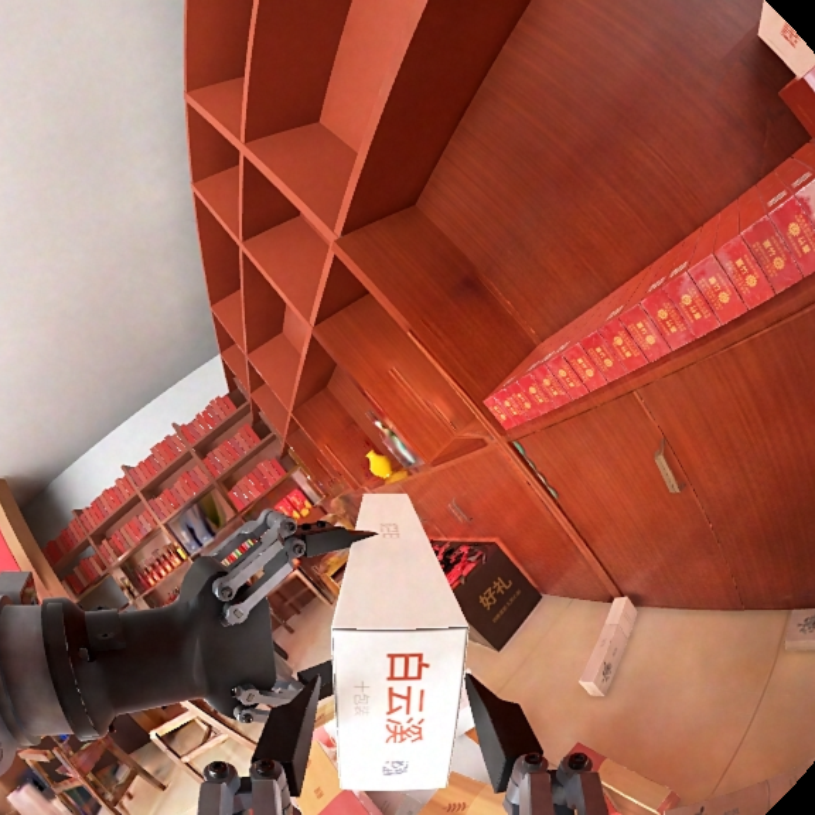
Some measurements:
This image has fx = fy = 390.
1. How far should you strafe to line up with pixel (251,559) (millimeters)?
Left: 64 mm.
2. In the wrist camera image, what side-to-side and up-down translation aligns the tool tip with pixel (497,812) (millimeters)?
Right: 120 mm, then down: 311 mm.
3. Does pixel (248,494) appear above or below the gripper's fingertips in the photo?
Above.
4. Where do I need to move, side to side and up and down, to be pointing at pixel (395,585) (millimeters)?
Right: 1 mm, then up: 42 mm.
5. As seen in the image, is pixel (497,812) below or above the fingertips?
Below.
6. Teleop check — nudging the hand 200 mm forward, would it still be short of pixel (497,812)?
No.
